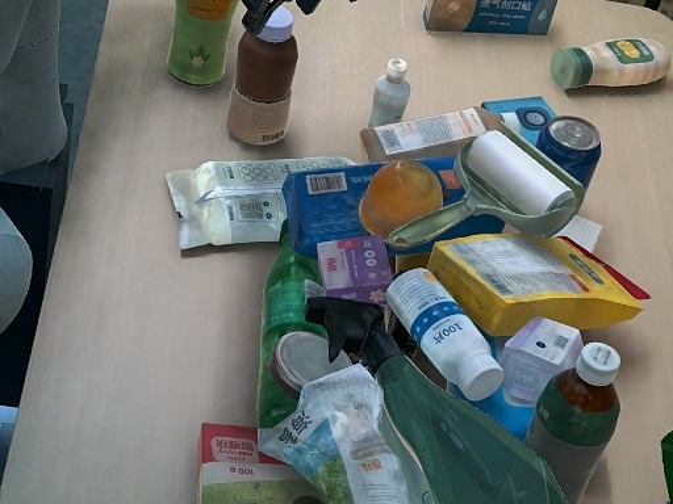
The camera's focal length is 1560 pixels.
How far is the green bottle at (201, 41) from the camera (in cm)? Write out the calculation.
True span ≈ 5.9 cm
Edges: (172, 37), (227, 45)
Apparent span = √((227 - 172)² + (45 - 37)²) = 56 px
Distance = focal length · true span / apparent span = 1560 · 5.9 / 56 = 164.4 cm
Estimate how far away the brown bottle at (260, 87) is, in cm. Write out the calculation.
True span ≈ 6.1 cm
Edges: (232, 83), (291, 92)
Apparent span = √((291 - 232)² + (92 - 83)²) = 60 px
Distance = focal length · true span / apparent span = 1560 · 6.1 / 60 = 158.6 cm
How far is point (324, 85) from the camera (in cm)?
174.5
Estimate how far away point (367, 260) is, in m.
1.398
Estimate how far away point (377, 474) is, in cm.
125.4
